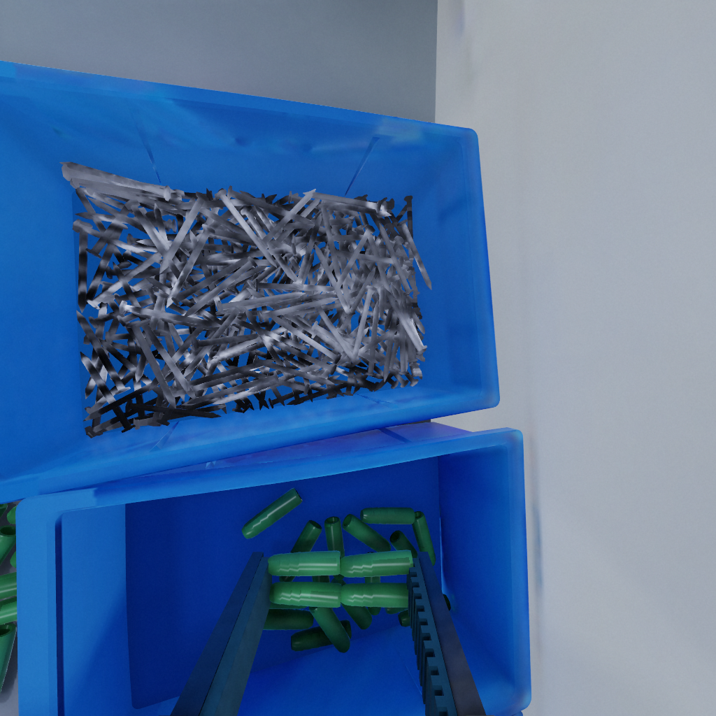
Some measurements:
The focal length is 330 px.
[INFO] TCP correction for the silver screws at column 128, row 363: Left 2.8 inches, then up 2.8 inches.
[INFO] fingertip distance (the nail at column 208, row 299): 4.1 inches.
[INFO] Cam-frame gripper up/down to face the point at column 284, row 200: Up.
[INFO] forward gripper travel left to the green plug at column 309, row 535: 0.7 inches.
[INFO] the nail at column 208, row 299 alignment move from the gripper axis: Left 1.7 inches, then up 3.7 inches.
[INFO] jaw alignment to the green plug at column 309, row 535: Left 0.5 inches, then up 0.1 inches.
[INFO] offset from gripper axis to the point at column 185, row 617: Left 2.3 inches, then down 0.9 inches.
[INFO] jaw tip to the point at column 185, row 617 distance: 2.5 inches.
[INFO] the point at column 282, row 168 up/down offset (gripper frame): Up 5.5 inches.
